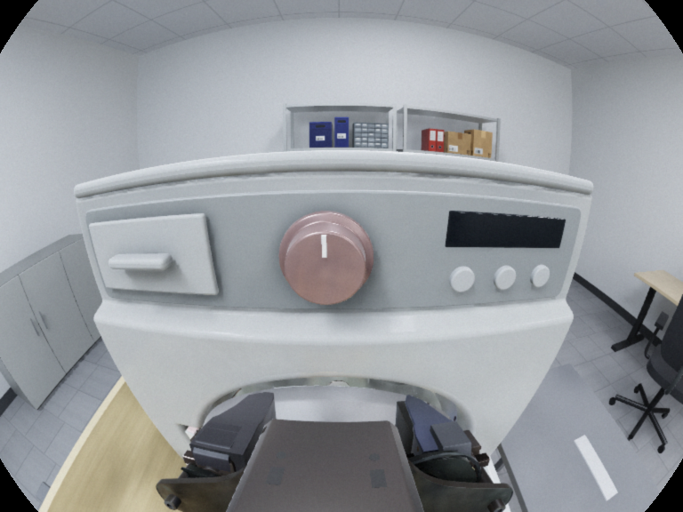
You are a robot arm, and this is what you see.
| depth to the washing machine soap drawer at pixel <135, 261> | 13 centimeters. |
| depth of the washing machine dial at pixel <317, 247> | 12 centimeters. |
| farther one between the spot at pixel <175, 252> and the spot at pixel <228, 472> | The spot at pixel <175, 252>. |
